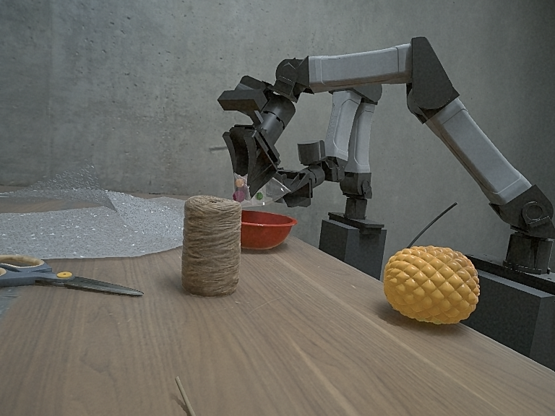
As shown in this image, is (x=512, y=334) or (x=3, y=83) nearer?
(x=512, y=334)

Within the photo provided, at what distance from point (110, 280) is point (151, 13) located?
44.62 inches

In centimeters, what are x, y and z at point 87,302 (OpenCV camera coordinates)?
(-19.5, 9.6, 36.2)

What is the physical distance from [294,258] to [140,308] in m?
0.302

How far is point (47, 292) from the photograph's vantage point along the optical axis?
1.229 feet

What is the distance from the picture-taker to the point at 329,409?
0.783 ft

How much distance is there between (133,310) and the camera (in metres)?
0.355

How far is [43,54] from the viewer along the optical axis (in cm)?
111.9

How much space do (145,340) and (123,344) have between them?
1.7 centimetres

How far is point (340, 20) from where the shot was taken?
153.9 centimetres

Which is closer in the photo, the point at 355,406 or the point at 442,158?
the point at 355,406

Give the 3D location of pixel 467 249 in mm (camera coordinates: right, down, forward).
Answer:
(1113, 244, 2078)

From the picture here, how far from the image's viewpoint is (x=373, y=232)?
1.006 metres

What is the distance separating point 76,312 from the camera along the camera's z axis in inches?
13.32

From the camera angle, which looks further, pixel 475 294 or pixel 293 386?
pixel 475 294

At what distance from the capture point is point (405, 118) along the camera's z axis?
1.760 meters

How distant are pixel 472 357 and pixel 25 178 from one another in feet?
4.276
